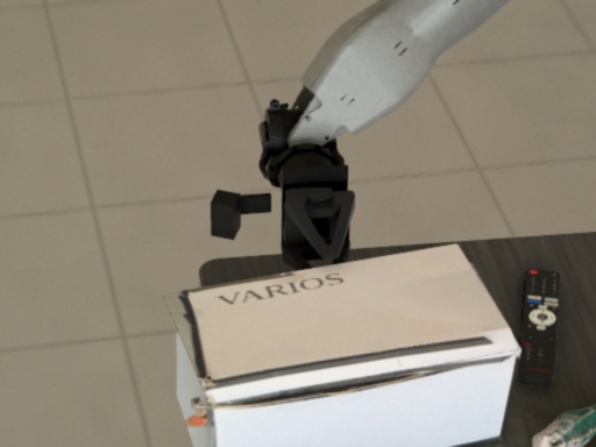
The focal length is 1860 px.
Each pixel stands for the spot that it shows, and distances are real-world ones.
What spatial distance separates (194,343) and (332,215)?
0.217 m

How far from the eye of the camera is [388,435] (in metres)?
1.725

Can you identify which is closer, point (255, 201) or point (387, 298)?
point (387, 298)

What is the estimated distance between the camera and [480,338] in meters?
1.696

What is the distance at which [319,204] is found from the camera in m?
1.819

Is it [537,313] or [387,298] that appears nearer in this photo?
[387,298]

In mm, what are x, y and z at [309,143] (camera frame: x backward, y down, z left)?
(-1896, -81, -11)

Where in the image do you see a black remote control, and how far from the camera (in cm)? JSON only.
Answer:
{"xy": [539, 293], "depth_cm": 193.6}

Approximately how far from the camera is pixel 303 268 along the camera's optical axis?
182.4 cm

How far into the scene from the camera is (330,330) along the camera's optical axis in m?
1.705

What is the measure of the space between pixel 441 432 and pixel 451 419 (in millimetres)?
18

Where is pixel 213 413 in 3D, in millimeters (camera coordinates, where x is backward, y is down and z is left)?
(-1647, 168, 75)

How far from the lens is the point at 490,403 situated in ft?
5.693

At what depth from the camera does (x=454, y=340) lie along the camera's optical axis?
1.691m

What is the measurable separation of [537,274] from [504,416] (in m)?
0.252

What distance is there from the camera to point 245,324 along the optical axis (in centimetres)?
171.3

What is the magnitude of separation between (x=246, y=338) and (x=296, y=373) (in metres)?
0.066
